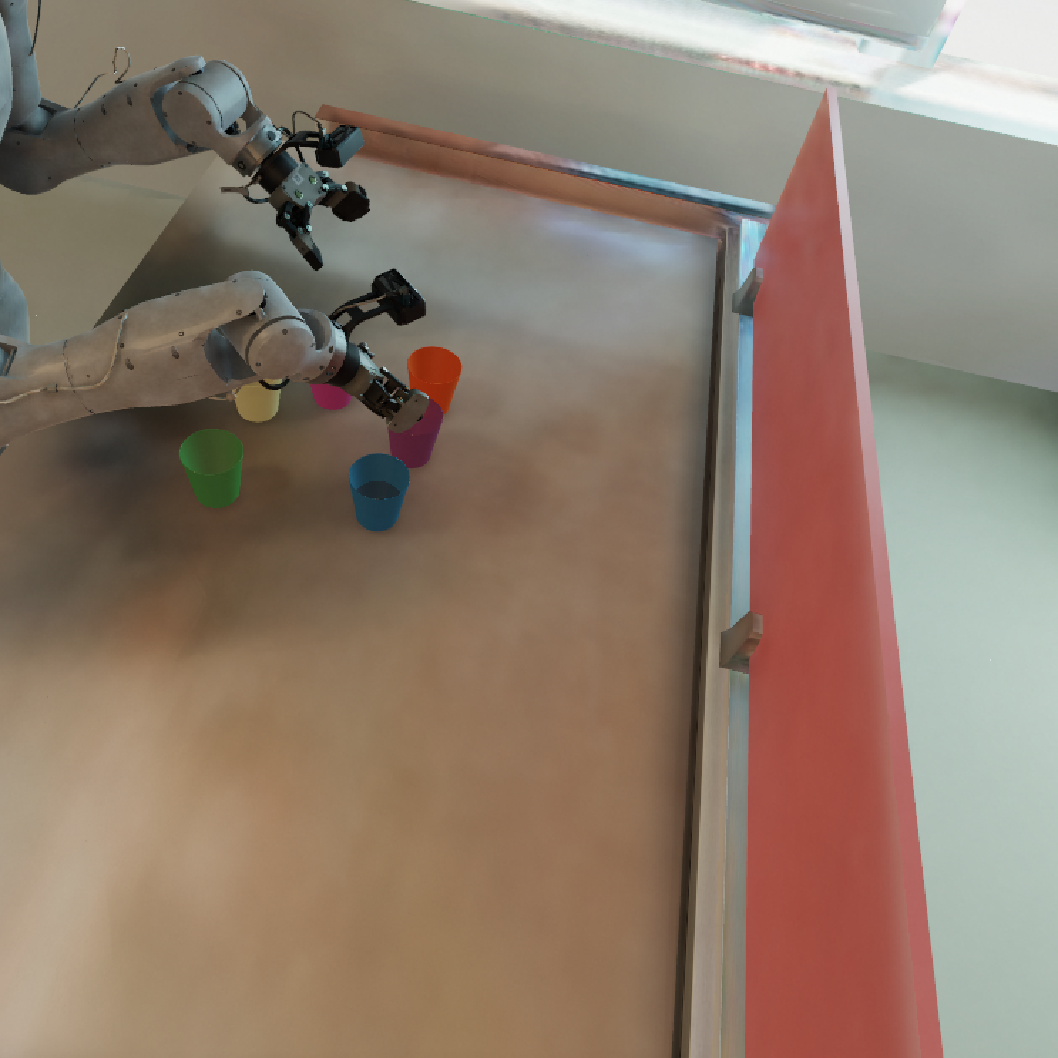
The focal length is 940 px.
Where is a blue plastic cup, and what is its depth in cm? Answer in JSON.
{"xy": [390, 477], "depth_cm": 124.8}
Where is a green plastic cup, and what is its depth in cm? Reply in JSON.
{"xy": [220, 489], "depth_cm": 119.7}
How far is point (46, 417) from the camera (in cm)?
96.6
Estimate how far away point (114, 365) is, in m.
0.938
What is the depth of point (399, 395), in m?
1.128
